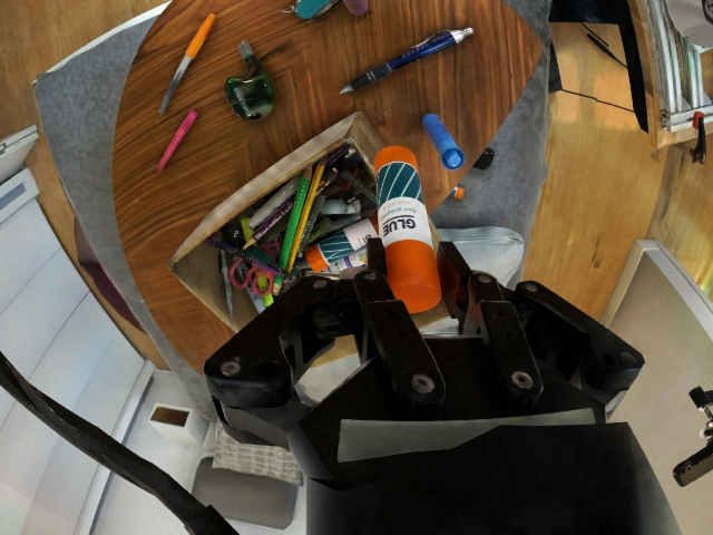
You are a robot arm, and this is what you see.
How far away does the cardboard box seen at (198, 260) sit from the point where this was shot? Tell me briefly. Looking through the camera, the cardboard box seen at (198, 260) is about 35.8 cm away.
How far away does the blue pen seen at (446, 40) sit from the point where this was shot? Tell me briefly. Looking through the camera, the blue pen seen at (446, 40) is about 25.7 cm away.
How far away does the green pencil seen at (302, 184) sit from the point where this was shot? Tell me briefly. Looking through the camera, the green pencil seen at (302, 184) is about 29.8 cm away.
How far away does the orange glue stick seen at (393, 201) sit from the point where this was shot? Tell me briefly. Looking through the camera, the orange glue stick seen at (393, 201) is about 17.6 cm away.
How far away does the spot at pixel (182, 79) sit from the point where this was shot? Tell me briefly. Looking through the camera, the spot at pixel (182, 79) is about 29.9 cm away.
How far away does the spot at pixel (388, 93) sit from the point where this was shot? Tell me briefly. Looking through the camera, the spot at pixel (388, 93) is about 30.5 cm away.
